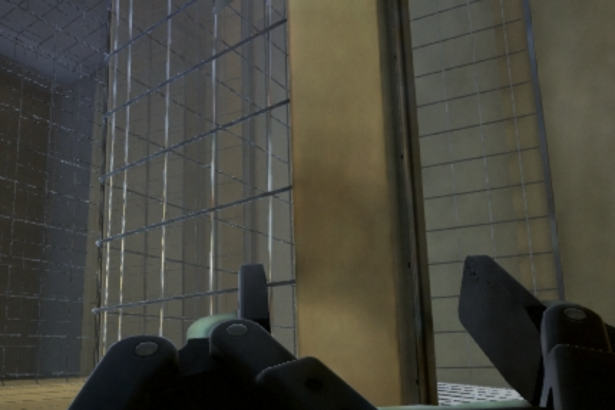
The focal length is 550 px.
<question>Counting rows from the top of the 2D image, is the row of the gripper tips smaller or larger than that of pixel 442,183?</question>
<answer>larger</answer>
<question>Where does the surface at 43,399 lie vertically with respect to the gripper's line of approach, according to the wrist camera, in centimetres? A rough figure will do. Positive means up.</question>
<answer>-18</answer>
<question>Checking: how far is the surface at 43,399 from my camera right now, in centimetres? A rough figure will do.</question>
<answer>41</answer>
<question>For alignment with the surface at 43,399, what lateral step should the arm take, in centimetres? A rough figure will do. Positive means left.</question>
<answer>+18</answer>
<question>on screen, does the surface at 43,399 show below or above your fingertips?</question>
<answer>below</answer>
